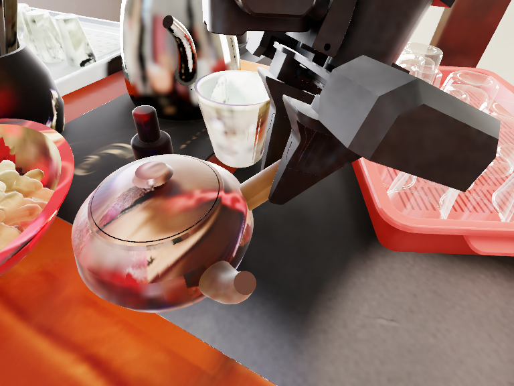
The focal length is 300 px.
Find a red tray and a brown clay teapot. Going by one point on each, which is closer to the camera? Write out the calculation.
Red tray: pixel (453, 237), depth: about 22.9 cm
Brown clay teapot: pixel (195, 273), depth: about 16.8 cm
Depths: 16.8 < 22.9
Closer: brown clay teapot
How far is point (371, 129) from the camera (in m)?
0.095
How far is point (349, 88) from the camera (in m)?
0.105
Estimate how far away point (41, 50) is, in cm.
44.4
